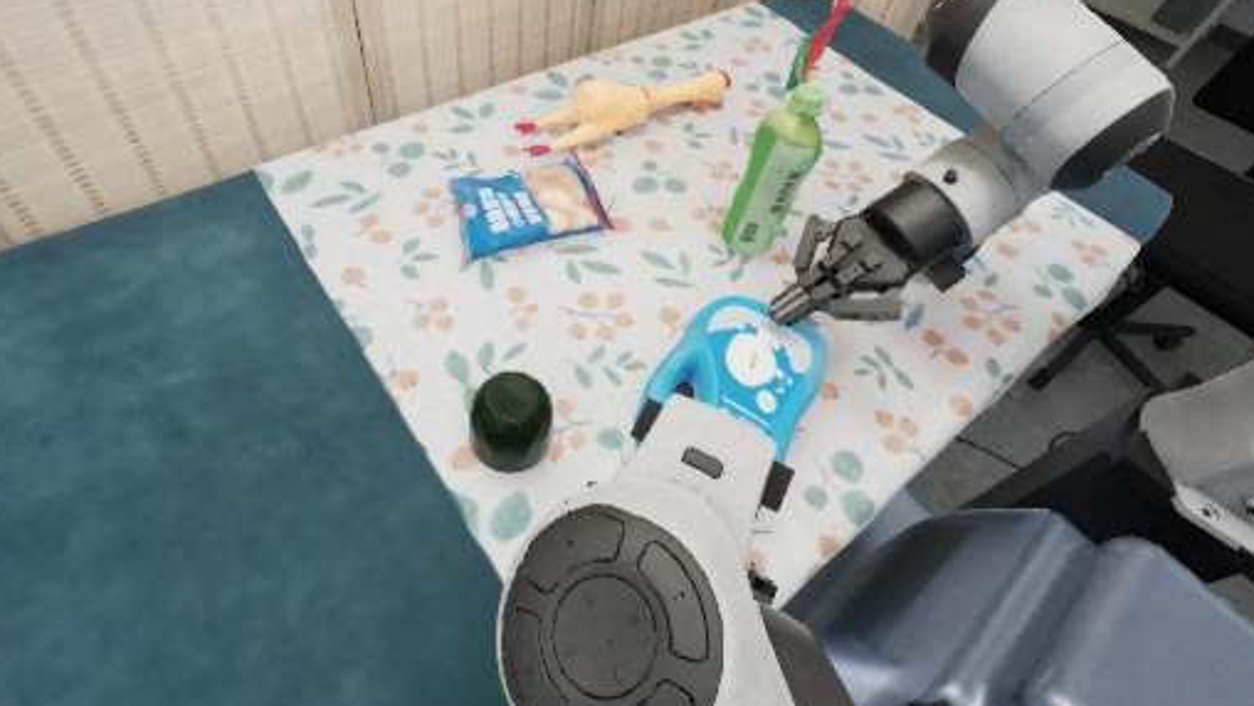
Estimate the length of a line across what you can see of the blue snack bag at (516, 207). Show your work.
Physical size ≈ 17.3 cm
Endpoints: (459, 222), (594, 187)
Size in pixels = √((594 − 459)² + (222 − 187)²) = 139 px
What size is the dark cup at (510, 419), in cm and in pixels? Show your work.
Physical size ≈ 9.2 cm
Endpoints: (510, 370), (510, 473)
Size in pixels = 473 − 370 = 103 px
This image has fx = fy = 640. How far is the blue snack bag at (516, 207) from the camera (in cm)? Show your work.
Depth = focal length × physical size ÷ size in pixels = 640 × 17.3 ÷ 139 = 79.7 cm
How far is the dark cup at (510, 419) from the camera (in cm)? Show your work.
Depth = focal length × physical size ÷ size in pixels = 640 × 9.2 ÷ 103 = 57.2 cm
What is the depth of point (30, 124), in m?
0.67
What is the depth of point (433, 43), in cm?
99.9
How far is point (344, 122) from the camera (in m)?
0.96
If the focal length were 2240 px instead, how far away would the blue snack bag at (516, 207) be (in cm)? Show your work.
Depth = focal length × physical size ÷ size in pixels = 2240 × 17.3 ÷ 139 = 278.8 cm
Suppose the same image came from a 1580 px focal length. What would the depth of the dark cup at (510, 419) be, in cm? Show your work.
Depth = focal length × physical size ÷ size in pixels = 1580 × 9.2 ÷ 103 = 141.1 cm
